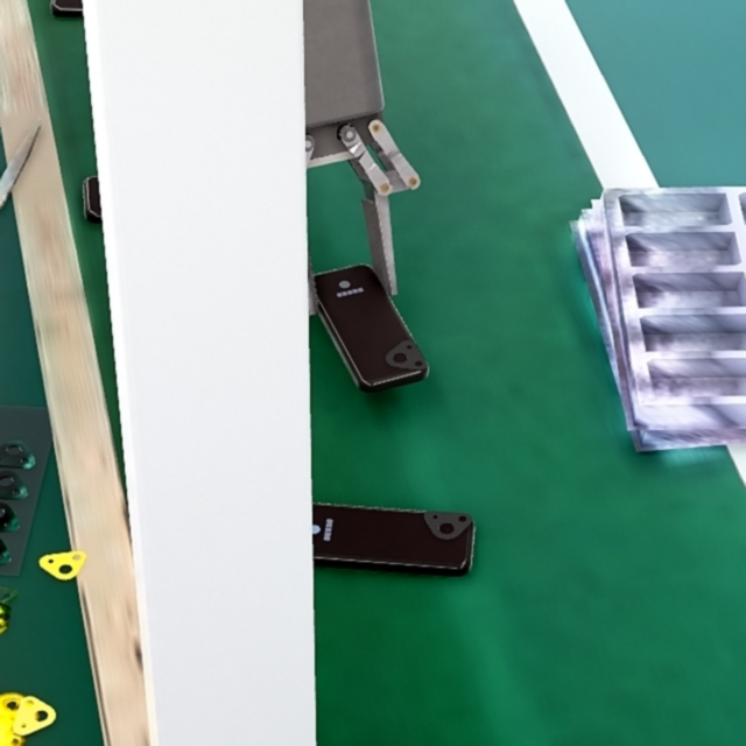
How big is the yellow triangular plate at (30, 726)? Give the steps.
Actual size ≈ 2.0 cm
Edge pixels: (17, 713), (50, 724)
Size in pixels = √((50 − 17)² + (724 − 713)²) = 35 px
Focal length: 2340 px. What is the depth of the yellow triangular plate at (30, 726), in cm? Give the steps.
Depth = focal length × actual size ÷ size in pixels = 2340 × 2.0 ÷ 35 = 133.7 cm
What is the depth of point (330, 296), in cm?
152.9
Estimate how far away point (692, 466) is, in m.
1.467
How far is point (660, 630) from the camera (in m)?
1.365
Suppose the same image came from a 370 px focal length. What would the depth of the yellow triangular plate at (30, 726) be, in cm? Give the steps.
Depth = focal length × actual size ÷ size in pixels = 370 × 2.0 ÷ 35 = 21.1 cm
